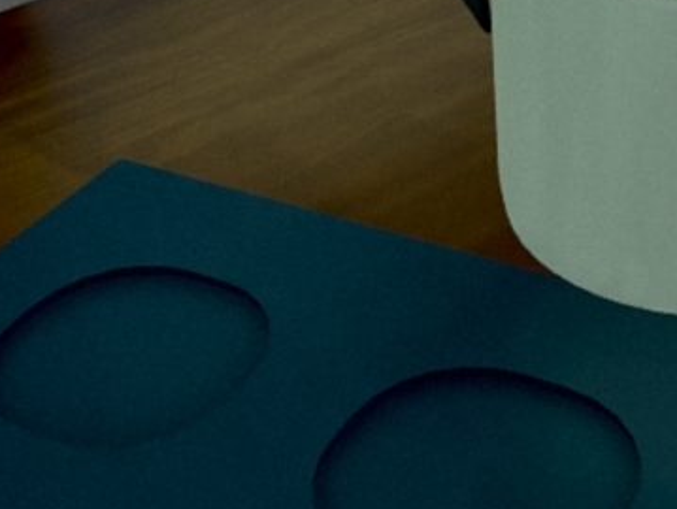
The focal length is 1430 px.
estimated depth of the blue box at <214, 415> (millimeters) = 356
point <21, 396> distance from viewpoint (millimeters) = 377
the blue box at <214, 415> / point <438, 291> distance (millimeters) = 71
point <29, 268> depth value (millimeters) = 419
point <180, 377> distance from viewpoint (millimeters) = 375
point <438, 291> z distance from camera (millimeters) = 385
